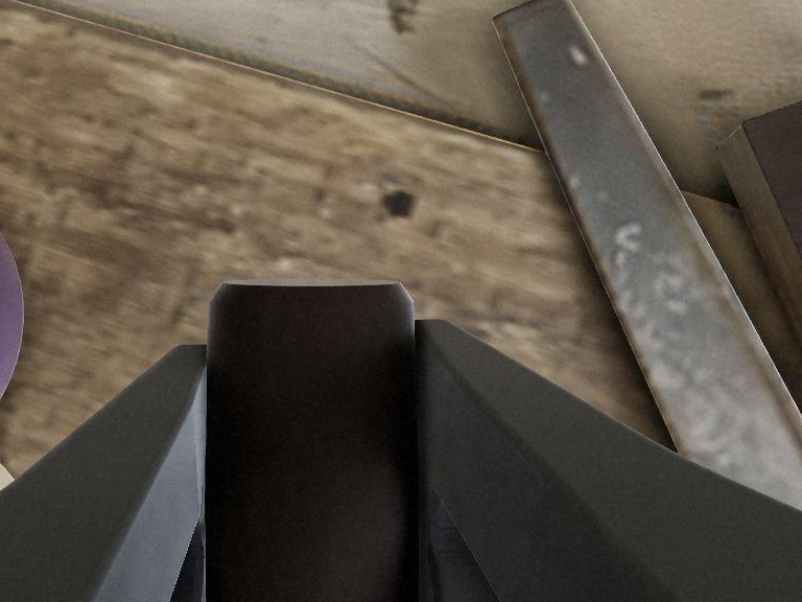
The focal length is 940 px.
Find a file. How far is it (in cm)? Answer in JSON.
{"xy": [613, 175], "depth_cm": 17.5}
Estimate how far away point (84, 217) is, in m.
0.192
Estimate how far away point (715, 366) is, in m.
0.165
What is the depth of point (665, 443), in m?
0.171
